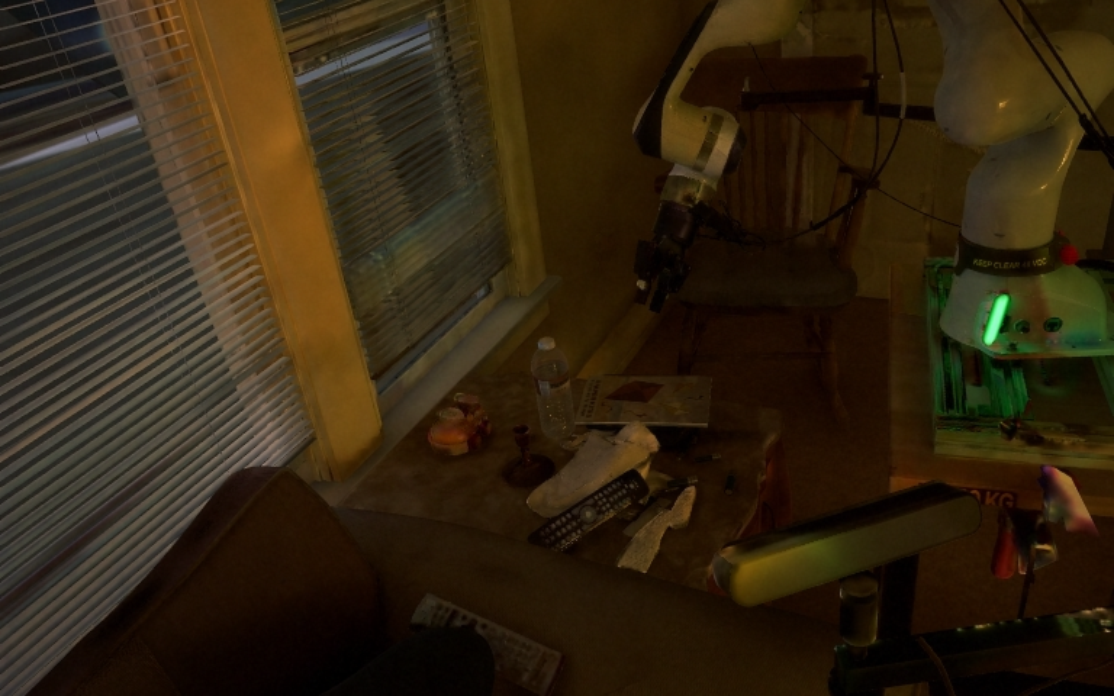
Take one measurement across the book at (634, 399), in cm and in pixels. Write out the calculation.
True size ≈ 22.6 cm
Edges: (581, 398), (709, 401)
Size in pixels = √((709 - 581)² + (401 - 398)²) = 128 px
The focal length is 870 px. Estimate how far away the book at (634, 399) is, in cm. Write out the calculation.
Distance = focal length × true size / size in pixels = 870 × 22.6 / 128 = 153.6 cm
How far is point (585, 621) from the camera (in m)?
1.013
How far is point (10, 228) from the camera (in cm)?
103.6
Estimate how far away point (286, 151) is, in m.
1.378
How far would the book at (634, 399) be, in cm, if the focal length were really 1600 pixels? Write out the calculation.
Distance = focal length × true size / size in pixels = 1600 × 22.6 / 128 = 282.5 cm
